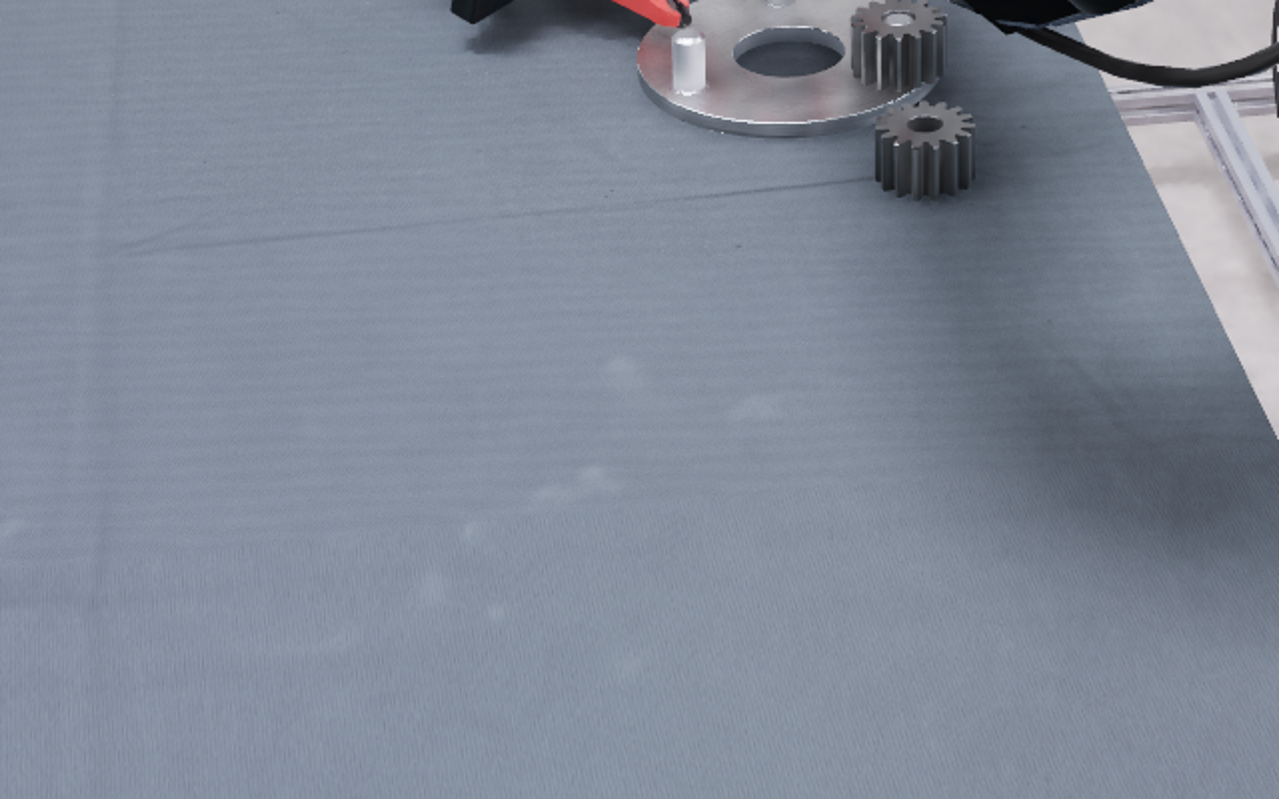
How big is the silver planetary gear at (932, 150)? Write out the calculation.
Actual size ≈ 4.2 cm
Endpoints: (875, 150), (974, 150)
Size in pixels = 974 − 875 = 99 px
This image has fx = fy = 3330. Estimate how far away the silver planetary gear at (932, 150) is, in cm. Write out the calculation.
Distance from the camera = focal length × actual size / size in pixels = 3330 × 4.2 / 99 = 141.3 cm
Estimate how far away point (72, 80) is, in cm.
153.0
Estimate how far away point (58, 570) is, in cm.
120.1
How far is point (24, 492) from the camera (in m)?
1.245
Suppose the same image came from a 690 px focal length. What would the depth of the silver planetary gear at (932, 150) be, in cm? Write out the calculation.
Distance from the camera = focal length × actual size / size in pixels = 690 × 4.2 / 99 = 29.3 cm
